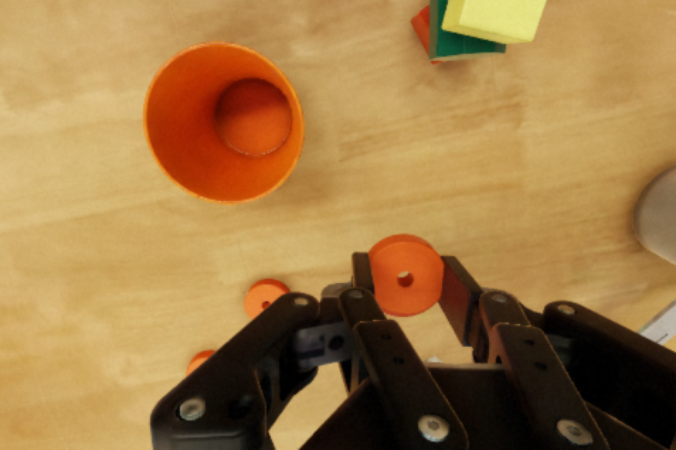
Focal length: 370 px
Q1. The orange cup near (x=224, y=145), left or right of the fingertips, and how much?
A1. Something like 108 mm to the left.

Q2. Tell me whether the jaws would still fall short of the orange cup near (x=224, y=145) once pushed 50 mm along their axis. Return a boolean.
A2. True

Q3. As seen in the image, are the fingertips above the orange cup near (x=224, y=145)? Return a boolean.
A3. False.

